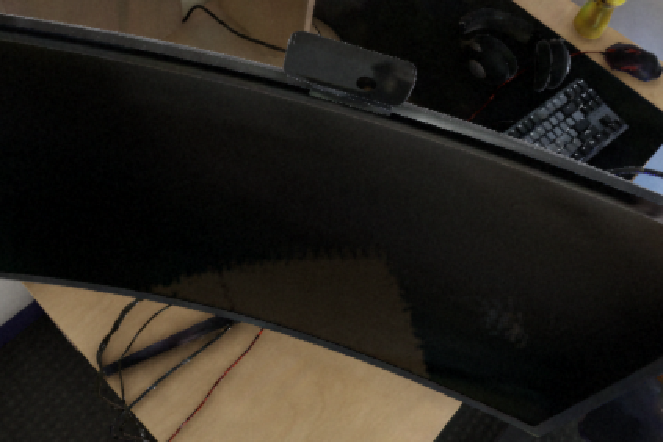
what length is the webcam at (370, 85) About 8.8 centimeters.
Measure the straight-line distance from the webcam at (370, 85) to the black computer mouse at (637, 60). About 105.4 centimeters.
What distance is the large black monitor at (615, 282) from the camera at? About 49.5 centimeters.
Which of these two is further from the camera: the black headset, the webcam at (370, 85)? The black headset.
